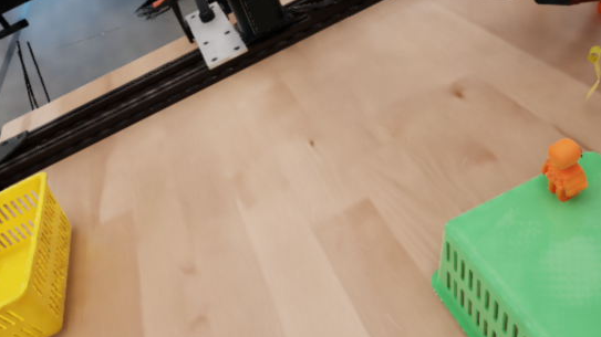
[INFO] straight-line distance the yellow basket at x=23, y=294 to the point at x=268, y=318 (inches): 6.6
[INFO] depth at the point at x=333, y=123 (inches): 18.2
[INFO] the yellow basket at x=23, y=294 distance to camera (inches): 13.3
